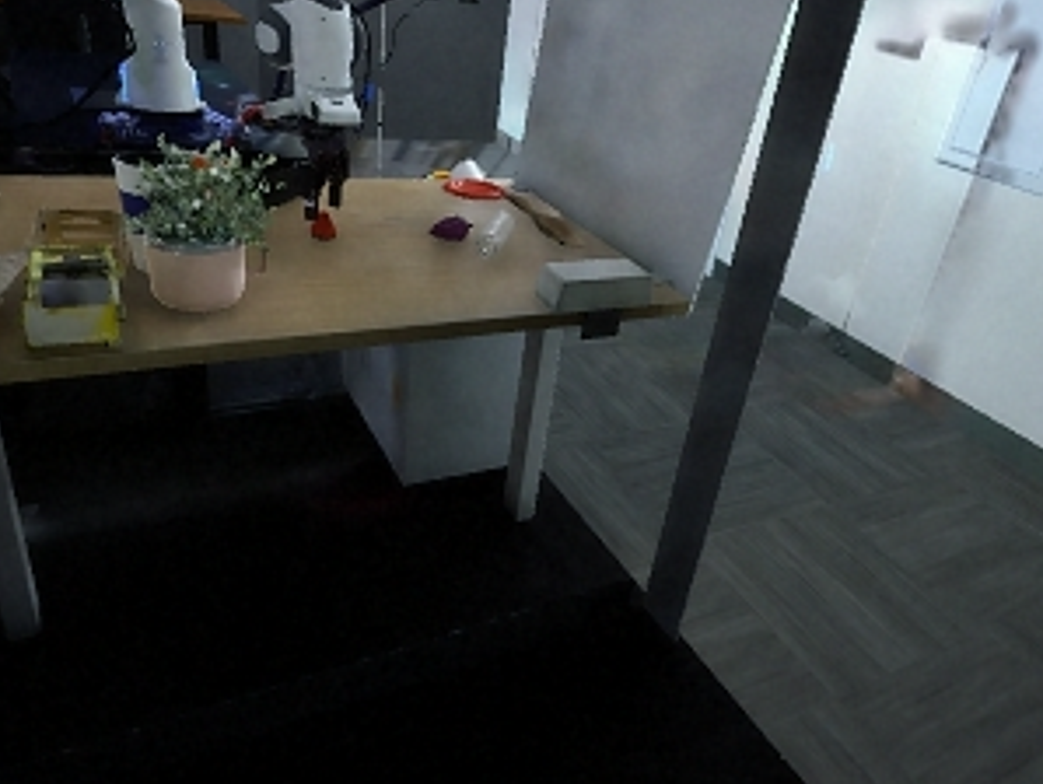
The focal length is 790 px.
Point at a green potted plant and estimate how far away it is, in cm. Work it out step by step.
Pixel: (190, 201)
Edge pixels: (136, 187), (270, 213)
Size in the image = √((270 − 136)² + (213 − 187)²) = 136 px
Real size ≈ 16.9 cm
Distance from the camera = focal length × real size / size in the image = 790 × 16.9 / 136 = 98.2 cm
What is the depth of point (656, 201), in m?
1.526
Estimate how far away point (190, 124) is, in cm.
187.5
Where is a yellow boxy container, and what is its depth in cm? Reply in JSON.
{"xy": [61, 306], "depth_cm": 90.9}
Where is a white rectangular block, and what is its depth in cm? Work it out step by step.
Pixel: (589, 288)
Edge pixels: (593, 259), (593, 339)
Size in the image = 339 − 259 = 80 px
Real size ≈ 13.4 cm
Distance from the camera = focal length × real size / size in the image = 790 × 13.4 / 80 = 132.3 cm
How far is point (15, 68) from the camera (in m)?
2.191
